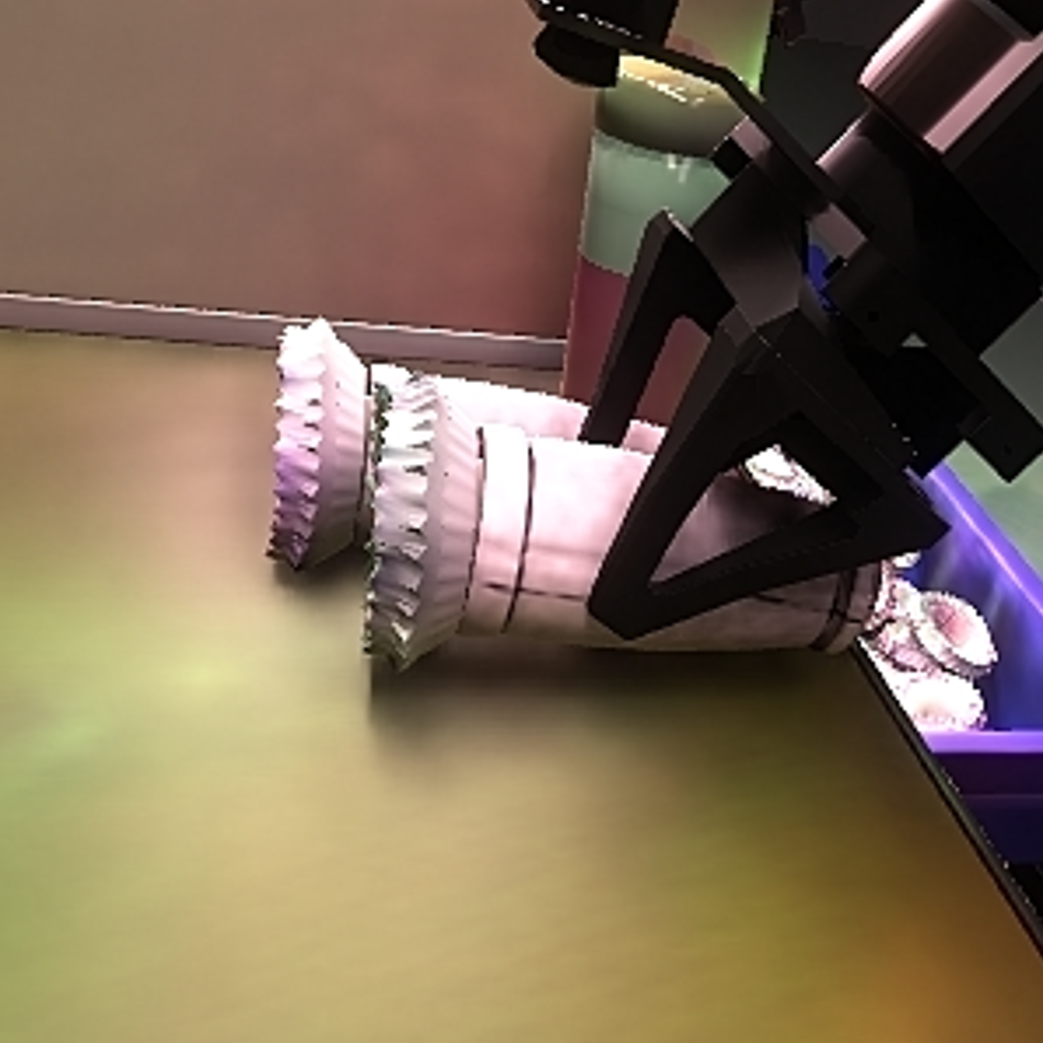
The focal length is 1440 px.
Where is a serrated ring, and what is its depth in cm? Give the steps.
Position in the image: (316, 453)
Edges: (311, 566), (327, 326)
Size in pixels = √((327 - 311)² + (566 - 326)²) = 241 px
Actual size ≈ 6.4 cm
Distance from the camera = focal length · actual size / size in pixels = 1440 · 6.4 / 241 = 38.2 cm
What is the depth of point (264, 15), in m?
0.46
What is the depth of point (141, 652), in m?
0.35
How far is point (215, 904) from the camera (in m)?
0.28
